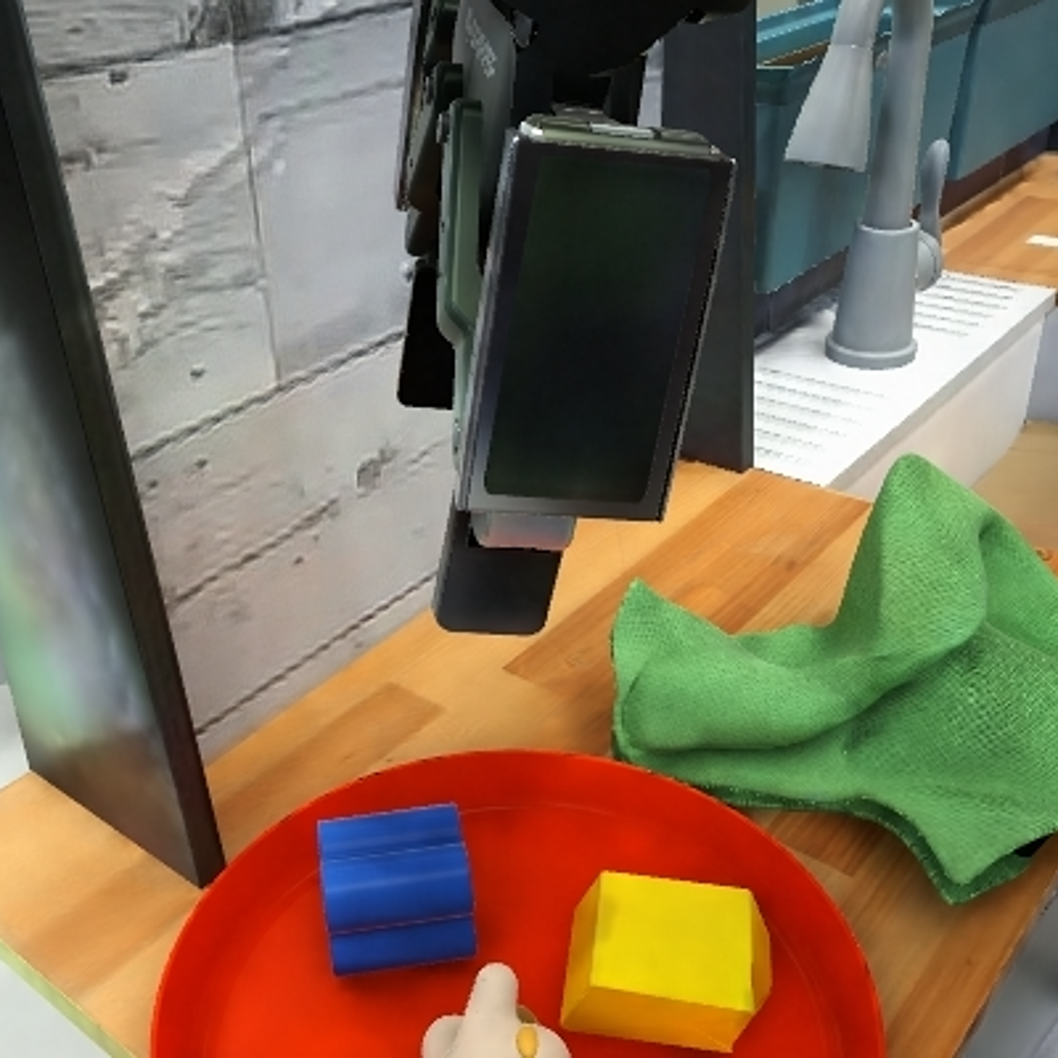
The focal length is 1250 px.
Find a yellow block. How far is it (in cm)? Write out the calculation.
Location: (696, 958)
Opposite edges: (569, 948), (772, 975)
Size in pixels = √((772 − 569)² + (975 − 948)²) = 205 px
Actual size ≈ 5.4 cm
Distance from the camera = focal length × actual size / size in pixels = 1250 × 5.4 / 205 = 32.9 cm
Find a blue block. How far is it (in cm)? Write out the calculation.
Location: (368, 895)
Opposite edges: (385, 812), (408, 967)
Size in pixels = √((408 − 385)² + (967 − 812)²) = 157 px
Actual size ≈ 4.2 cm
Distance from the camera = focal length × actual size / size in pixels = 1250 × 4.2 / 157 = 33.4 cm
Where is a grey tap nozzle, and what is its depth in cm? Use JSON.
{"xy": [845, 64], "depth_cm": 57.4}
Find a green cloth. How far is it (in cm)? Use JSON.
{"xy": [977, 704], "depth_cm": 39.4}
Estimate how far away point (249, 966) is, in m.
0.354
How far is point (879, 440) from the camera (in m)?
0.623
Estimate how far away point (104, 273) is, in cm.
35.7
